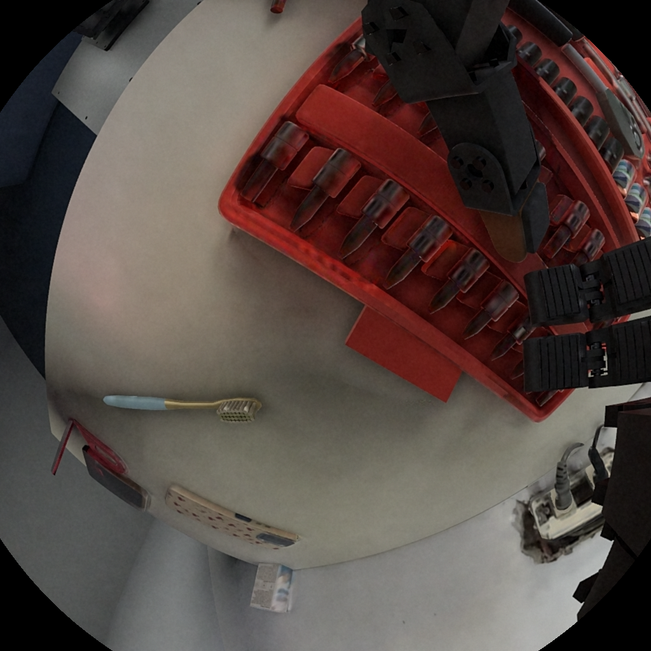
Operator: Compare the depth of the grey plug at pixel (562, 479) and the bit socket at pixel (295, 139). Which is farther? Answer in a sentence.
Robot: Of the grey plug at pixel (562, 479) and the bit socket at pixel (295, 139), the one with the larger depth is the grey plug.
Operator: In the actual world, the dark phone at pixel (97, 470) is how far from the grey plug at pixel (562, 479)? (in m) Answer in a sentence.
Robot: The 3D distance between the dark phone at pixel (97, 470) and the grey plug at pixel (562, 479) comes to 0.576 meters.
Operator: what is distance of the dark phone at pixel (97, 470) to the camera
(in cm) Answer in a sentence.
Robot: The range from the camera to the dark phone at pixel (97, 470) is 25.0 centimeters.
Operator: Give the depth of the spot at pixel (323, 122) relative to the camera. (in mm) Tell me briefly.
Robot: The spot at pixel (323, 122) sits 86 millimeters from the camera.
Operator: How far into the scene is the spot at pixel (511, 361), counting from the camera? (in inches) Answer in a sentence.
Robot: The spot at pixel (511, 361) appears at a camera distance of 5.3 inches.
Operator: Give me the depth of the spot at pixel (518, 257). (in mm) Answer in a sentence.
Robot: The estimated depth of the spot at pixel (518, 257) from the camera is 84 millimeters.
